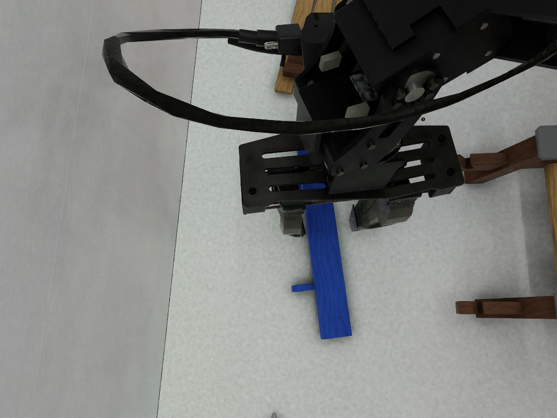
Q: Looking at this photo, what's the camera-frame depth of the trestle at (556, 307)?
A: roughly 0.320 meters
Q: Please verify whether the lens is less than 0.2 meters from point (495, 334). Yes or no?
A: no
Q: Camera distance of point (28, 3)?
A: roughly 0.230 meters
